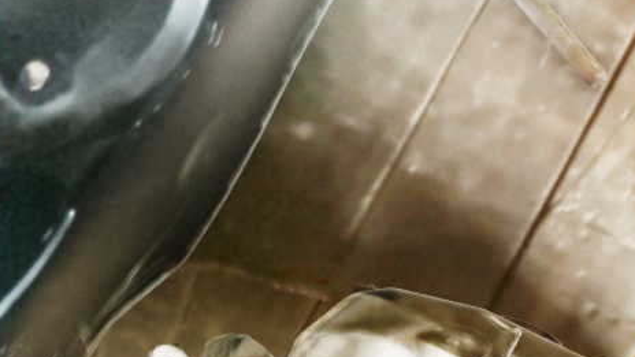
Operator: How far back from the lens is the surface at (266, 81)? Give it in feet.
Robot: 7.3 feet.
Operator: How far back from the lens is the surface at (59, 270)? Give it in feet.
Robot: 6.6 feet.
Operator: How far back from the lens is the surface at (44, 264)? Give it in feet.
Robot: 6.5 feet.
Operator: How far back from the lens is the surface at (170, 116)? Give it in feet.
Robot: 6.7 feet.
Operator: How far back from the lens is the surface at (226, 80)? Give it in feet.
Robot: 6.9 feet.
Operator: How far back from the lens is the surface at (14, 237)? Give it in feet.
Robot: 6.5 feet.
Operator: What depth would a depth sensor at the camera report for the surface at (543, 11)? Give it in feet.
Robot: 7.4 feet.
